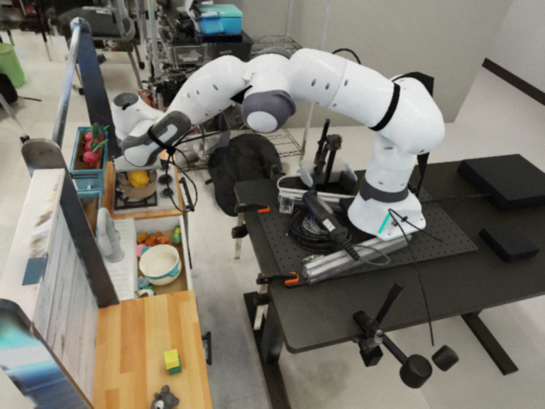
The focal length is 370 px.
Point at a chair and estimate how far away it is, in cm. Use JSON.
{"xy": [119, 28], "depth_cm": 272.2}
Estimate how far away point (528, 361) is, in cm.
163.7
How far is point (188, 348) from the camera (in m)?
0.926
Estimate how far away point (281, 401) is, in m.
1.367
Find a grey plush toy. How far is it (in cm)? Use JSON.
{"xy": [169, 399], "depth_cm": 81.0}
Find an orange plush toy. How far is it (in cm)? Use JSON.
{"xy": [159, 237], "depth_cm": 120.5}
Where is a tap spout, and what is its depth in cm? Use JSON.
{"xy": [104, 239], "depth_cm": 93.8}
